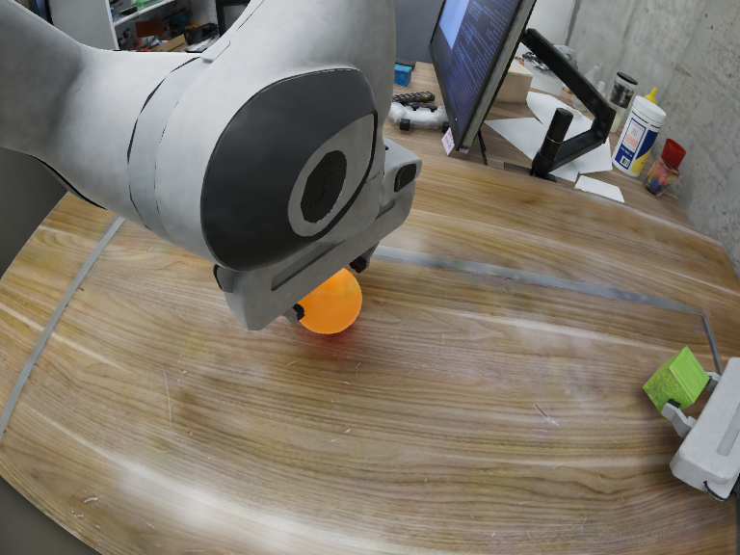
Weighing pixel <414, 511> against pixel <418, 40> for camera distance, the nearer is pixel <414, 511>.
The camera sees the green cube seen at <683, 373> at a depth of 11.6 inches.
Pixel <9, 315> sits 14.8 inches from the camera.
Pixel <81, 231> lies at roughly 19.2 inches from the camera.
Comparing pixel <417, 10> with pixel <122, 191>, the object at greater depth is pixel <417, 10>.
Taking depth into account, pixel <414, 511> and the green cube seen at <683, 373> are 13.1 inches apart.
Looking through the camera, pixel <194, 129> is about 4.2 inches away.
